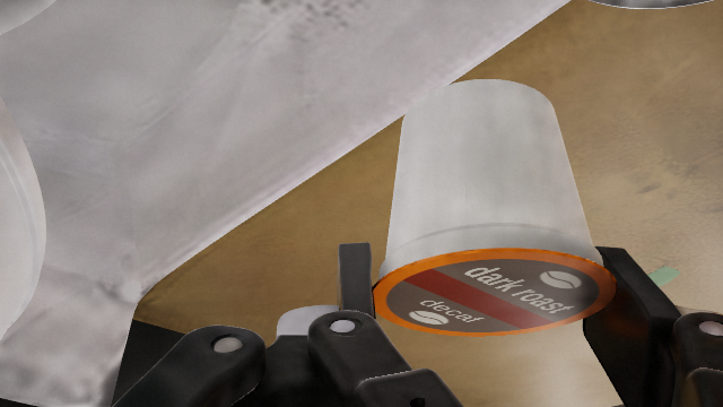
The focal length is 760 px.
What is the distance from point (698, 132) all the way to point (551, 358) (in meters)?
0.37

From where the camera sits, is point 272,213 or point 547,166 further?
point 272,213

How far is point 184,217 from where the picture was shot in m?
0.49

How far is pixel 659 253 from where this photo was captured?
54.5cm

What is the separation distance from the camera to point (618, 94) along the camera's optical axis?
1.281ft

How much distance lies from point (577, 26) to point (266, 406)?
28.1cm

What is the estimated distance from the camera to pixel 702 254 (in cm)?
54.6

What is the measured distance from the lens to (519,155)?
15.0 centimetres

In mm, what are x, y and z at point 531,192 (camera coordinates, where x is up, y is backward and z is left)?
(2, -145, -33)

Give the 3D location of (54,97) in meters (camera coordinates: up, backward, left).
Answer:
(0.055, -0.393, 0.159)

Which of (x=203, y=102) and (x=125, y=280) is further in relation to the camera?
(x=125, y=280)

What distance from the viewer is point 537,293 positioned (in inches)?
6.01

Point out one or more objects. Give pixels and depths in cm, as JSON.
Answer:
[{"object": "coffee pod", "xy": [482, 207], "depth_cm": 14.3}]

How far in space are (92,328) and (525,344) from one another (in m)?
0.38

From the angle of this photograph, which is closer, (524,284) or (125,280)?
(524,284)

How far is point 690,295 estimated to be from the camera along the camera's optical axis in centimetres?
60.7

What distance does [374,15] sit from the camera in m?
0.34

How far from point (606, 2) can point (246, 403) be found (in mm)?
205
